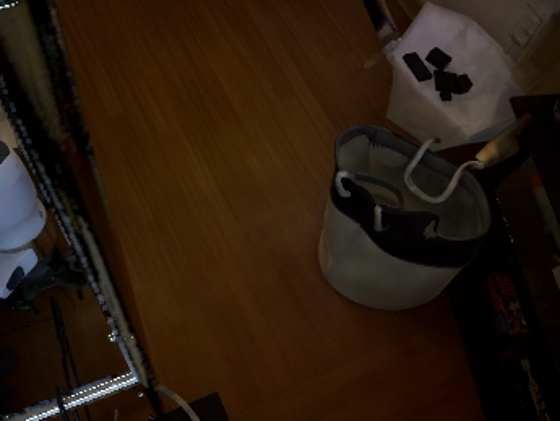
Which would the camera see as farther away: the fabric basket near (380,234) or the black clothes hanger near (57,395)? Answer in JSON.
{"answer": "fabric basket"}
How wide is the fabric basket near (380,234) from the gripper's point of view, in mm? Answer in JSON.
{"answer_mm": 380}
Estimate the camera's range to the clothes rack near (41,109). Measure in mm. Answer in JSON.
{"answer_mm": 167}
